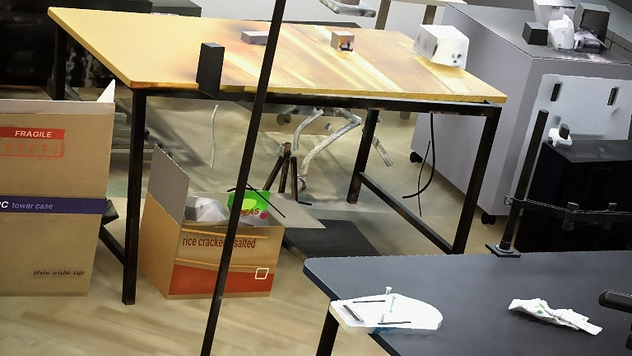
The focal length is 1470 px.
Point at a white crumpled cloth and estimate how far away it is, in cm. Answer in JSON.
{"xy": [564, 316], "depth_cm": 374.3}
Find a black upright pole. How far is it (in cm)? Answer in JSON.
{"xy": [535, 137], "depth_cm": 404.4}
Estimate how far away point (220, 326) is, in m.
5.009
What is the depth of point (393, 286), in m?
3.772
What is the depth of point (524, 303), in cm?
374.2
